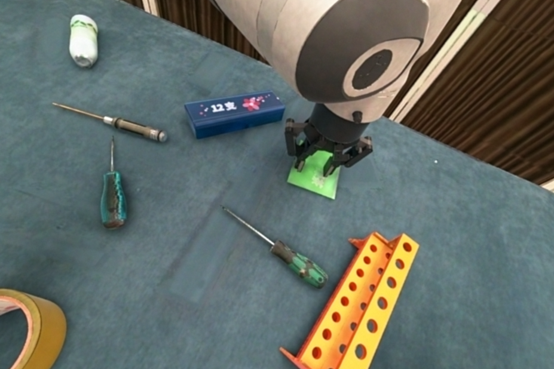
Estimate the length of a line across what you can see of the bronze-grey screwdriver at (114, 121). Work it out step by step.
True span ≈ 17.7 cm
Opposite edges: (52, 103), (167, 137)
Span in the image = √((167 − 52)² + (137 − 103)²) = 120 px
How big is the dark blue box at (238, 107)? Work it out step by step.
True span ≈ 16.1 cm
Opposite edges: (188, 116), (280, 101)
Span in the image = √((280 − 188)² + (116 − 101)²) = 93 px
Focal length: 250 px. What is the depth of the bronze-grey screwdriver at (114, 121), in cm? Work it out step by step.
Distance = focal length × true span ÷ span in the image = 250 × 17.7 ÷ 120 = 36.9 cm
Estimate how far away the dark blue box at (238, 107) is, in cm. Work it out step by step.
Distance = focal length × true span ÷ span in the image = 250 × 16.1 ÷ 93 = 43.3 cm
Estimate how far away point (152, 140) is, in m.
0.408
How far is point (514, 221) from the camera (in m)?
0.511
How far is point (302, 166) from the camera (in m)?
0.420
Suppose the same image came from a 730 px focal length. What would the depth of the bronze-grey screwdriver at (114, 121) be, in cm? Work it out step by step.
Distance = focal length × true span ÷ span in the image = 730 × 17.7 ÷ 120 = 107.7 cm
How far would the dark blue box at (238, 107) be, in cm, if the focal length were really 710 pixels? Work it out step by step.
Distance = focal length × true span ÷ span in the image = 710 × 16.1 ÷ 93 = 122.9 cm
